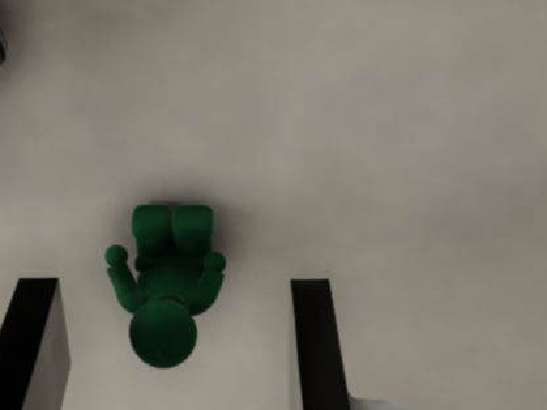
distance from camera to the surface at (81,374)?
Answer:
The camera is 0.192 m from the surface at (81,374).
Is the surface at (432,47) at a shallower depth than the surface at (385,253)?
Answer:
yes
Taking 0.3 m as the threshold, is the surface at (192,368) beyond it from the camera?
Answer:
no
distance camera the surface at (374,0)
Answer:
0.144 m or so.
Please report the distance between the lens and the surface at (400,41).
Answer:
0.148 m from the camera.
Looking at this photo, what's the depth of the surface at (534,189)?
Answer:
Its depth is about 0.168 m.
